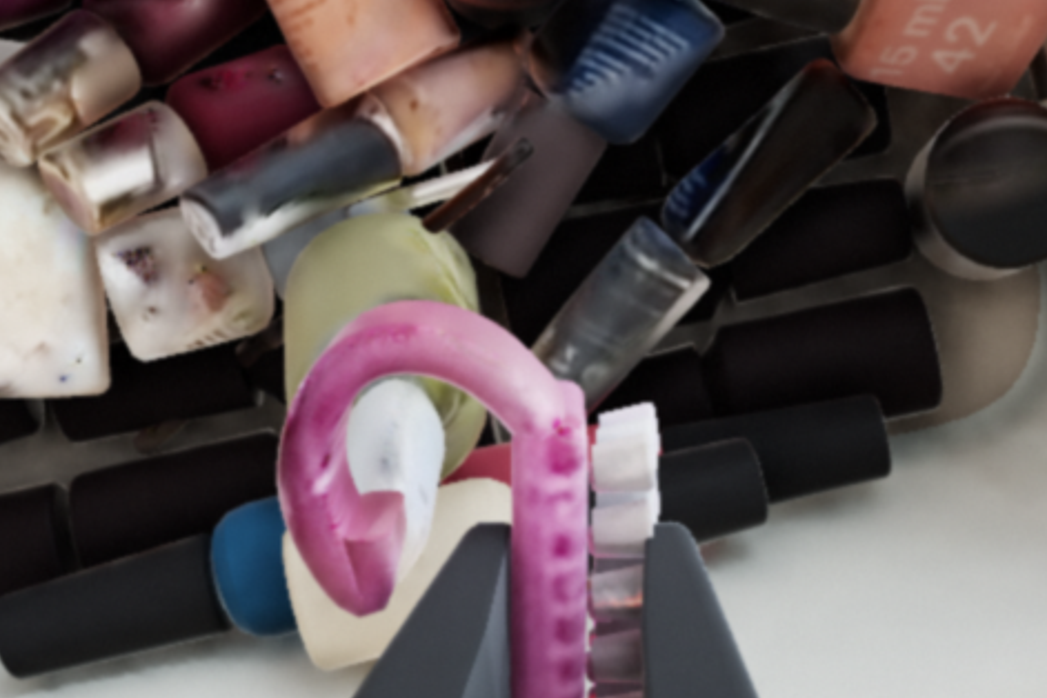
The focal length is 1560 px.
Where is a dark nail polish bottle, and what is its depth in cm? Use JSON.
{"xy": [803, 138], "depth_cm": 26.9}
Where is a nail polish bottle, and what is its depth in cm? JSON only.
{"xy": [114, 192], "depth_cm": 25.2}
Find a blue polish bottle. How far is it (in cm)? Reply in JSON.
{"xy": [210, 599], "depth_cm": 26.3}
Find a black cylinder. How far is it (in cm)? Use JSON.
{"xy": [1008, 176], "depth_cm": 26.7}
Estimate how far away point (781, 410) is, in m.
0.27
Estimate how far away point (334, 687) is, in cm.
24.6
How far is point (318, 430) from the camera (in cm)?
11.4
